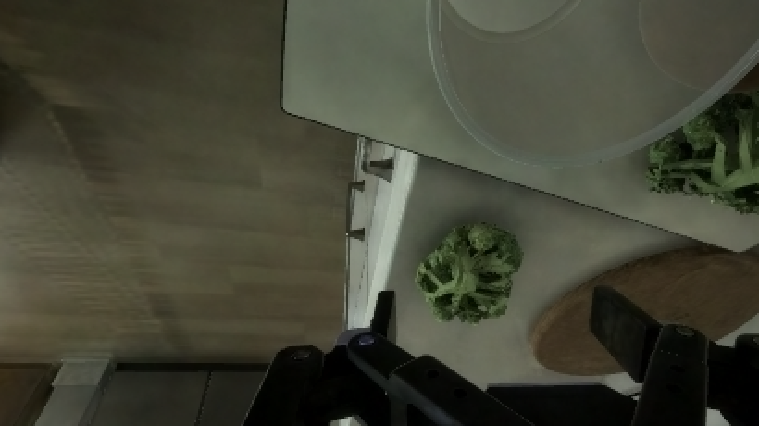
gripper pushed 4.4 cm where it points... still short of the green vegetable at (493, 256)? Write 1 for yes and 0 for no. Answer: 0
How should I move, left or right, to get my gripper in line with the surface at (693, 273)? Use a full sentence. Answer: Horizontally, the surface at (693, 273) is offset from the gripper to the right.
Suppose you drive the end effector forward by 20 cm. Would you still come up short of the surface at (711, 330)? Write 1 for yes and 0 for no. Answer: 0
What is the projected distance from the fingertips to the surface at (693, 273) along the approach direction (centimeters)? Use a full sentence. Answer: Counting only the direction the gripper points, the surface at (693, 273) is ahead of the jaw tips by 7.8 cm.
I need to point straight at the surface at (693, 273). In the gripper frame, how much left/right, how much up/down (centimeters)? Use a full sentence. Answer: The in-plane displacement from the gripper axis to the surface at (693, 273) amounts to 15.6 cm to the right and 2.0 cm down.
